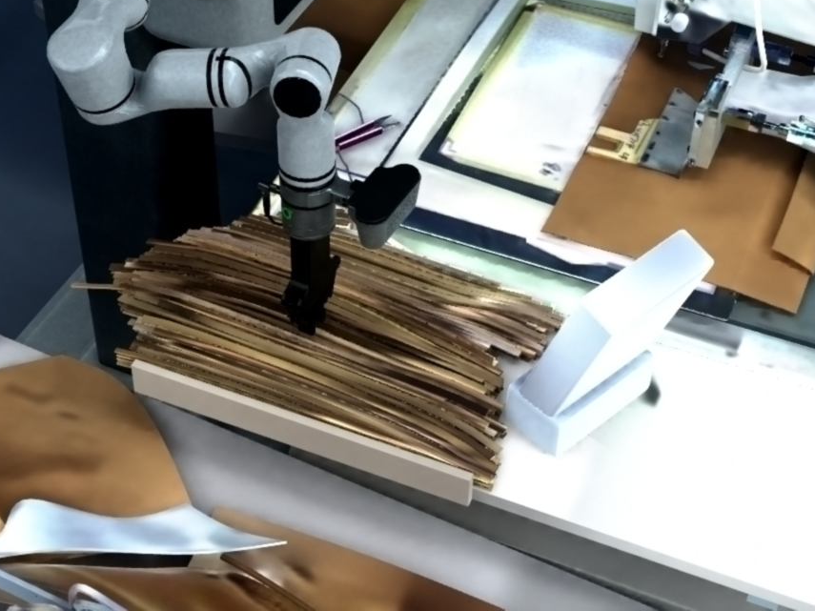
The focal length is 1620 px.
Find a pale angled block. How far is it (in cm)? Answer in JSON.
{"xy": [635, 300], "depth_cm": 153.2}
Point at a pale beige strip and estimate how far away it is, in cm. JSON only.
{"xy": [411, 367], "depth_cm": 174.8}
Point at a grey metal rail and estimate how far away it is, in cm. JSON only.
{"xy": [1, 579], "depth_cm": 148.4}
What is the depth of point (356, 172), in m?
2.021
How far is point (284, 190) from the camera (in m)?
1.634
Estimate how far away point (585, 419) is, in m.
1.675
